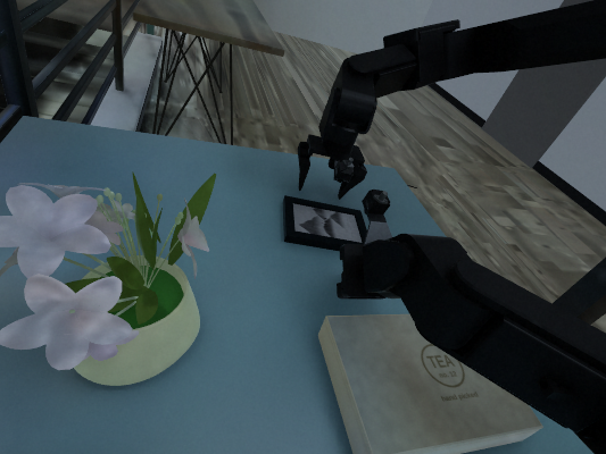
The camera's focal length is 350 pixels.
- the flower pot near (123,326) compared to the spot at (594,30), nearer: The flower pot near (123,326)
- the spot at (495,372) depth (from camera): 30.7 cm
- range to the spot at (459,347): 32.9 cm
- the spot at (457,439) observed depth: 35.3 cm
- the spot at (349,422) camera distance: 36.0 cm
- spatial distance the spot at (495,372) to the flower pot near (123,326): 31.0 cm
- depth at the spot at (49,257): 23.9 cm
